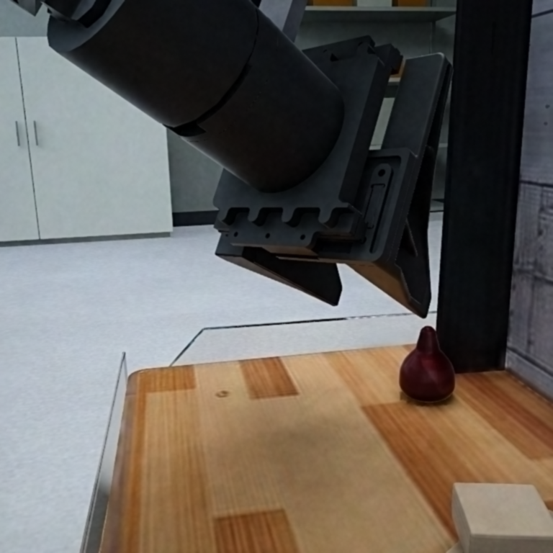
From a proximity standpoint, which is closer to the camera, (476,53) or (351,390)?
(476,53)

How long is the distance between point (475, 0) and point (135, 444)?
291 mm

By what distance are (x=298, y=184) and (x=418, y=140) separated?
0.175 ft

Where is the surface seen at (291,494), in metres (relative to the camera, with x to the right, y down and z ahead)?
(0.006, 0.094, 0.270)

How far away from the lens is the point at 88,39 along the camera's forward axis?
19.2 centimetres

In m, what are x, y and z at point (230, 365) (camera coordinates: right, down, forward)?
(-0.030, 0.059, 0.414)

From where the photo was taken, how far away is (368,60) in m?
0.262

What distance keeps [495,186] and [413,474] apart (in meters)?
0.175

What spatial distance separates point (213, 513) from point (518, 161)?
0.835 feet

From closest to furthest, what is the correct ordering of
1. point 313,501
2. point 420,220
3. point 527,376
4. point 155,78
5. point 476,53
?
point 155,78
point 313,501
point 420,220
point 476,53
point 527,376

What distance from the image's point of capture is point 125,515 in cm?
25.8

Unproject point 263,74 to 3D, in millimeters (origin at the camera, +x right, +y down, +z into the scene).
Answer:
(-4, -72, 224)

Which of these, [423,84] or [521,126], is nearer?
[423,84]

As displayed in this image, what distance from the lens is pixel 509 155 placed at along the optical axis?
0.360 meters

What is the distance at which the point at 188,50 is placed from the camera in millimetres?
203

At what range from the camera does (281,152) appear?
0.246 meters

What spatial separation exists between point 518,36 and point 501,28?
11mm

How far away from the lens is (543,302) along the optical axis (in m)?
0.349

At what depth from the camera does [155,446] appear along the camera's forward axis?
0.312m

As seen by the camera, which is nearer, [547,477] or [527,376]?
[547,477]

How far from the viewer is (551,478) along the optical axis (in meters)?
0.276

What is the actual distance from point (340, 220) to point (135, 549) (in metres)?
0.149

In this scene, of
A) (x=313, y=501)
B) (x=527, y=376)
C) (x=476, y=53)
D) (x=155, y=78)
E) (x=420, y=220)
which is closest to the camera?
(x=155, y=78)
